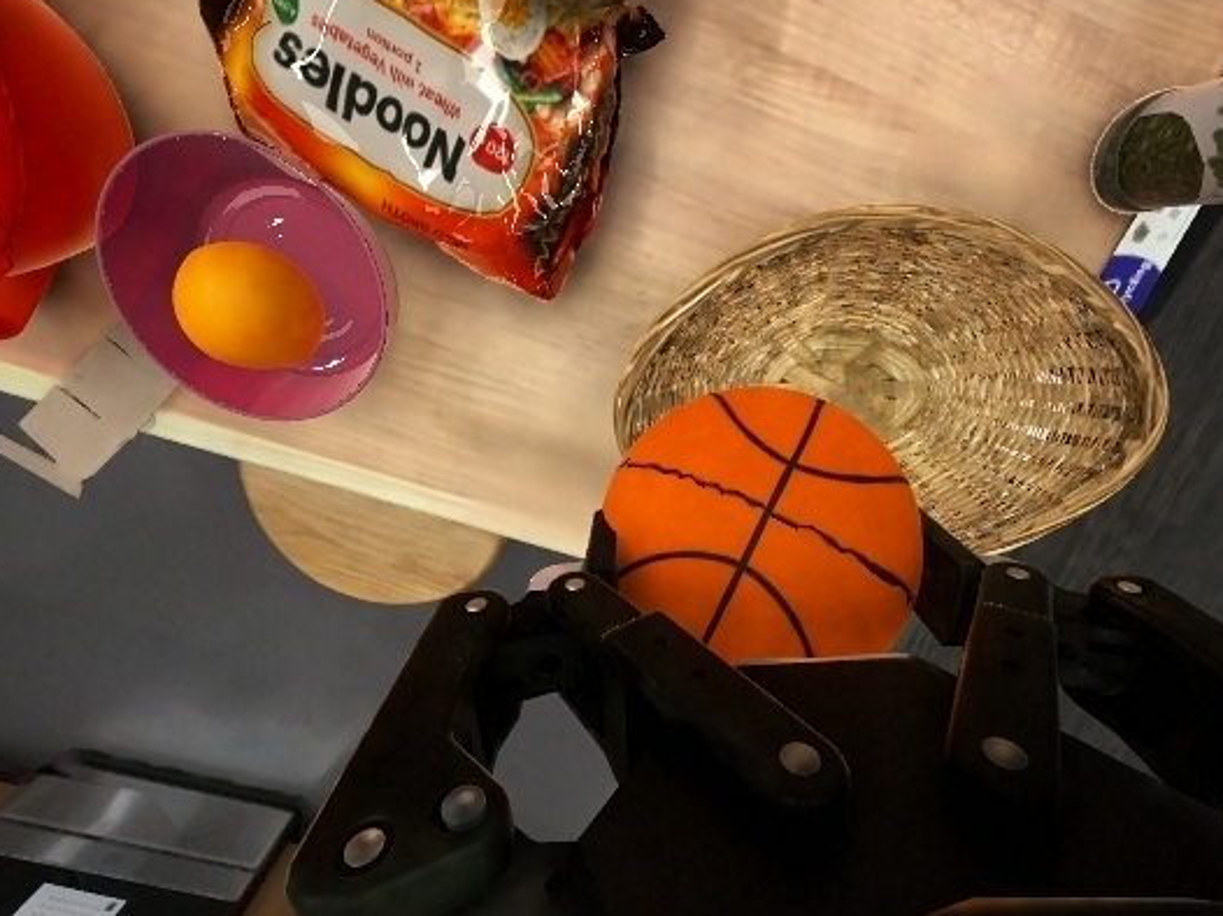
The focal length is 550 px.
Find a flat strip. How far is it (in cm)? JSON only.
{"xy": [112, 391], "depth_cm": 30.7}
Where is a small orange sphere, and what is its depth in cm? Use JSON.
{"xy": [242, 310], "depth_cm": 23.7}
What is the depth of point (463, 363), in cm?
30.1
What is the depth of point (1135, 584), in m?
0.108
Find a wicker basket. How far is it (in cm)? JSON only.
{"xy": [826, 349], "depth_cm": 29.1}
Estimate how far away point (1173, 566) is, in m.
1.490
